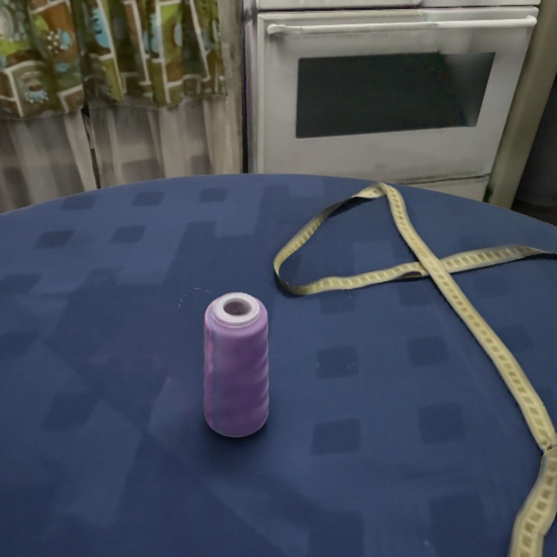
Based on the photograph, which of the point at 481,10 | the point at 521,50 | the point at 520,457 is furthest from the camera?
the point at 521,50

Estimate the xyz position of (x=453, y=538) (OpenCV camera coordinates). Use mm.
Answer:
(109, 161, 329)

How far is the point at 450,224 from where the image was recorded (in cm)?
62.5

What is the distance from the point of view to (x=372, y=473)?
0.363 meters

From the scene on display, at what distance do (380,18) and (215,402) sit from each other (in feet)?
4.183

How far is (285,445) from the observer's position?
37.9 centimetres

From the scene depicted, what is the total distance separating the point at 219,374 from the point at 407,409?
0.510ft

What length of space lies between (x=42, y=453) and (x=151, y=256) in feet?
0.788

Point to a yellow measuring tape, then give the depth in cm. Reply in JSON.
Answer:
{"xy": [539, 512], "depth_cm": 34.1}

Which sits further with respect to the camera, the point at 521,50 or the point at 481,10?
the point at 521,50

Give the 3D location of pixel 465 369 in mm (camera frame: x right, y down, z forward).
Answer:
(155, 76, 442)

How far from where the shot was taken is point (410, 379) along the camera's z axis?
0.432m

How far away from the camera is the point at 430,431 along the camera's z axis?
1.285 feet

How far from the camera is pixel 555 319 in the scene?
494 millimetres

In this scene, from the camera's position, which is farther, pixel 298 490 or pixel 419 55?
pixel 419 55

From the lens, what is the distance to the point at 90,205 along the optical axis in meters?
0.635

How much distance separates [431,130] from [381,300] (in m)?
1.222

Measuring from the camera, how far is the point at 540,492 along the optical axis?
1.152 feet

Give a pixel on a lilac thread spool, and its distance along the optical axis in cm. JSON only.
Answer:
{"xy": [231, 390], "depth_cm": 34.9}

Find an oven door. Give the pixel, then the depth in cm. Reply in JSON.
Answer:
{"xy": [342, 124], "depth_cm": 150.0}
